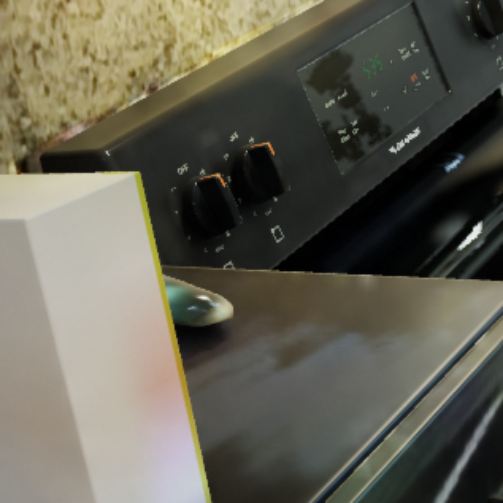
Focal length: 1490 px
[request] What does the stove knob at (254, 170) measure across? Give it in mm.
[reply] 38
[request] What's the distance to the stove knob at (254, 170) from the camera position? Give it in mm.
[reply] 1141
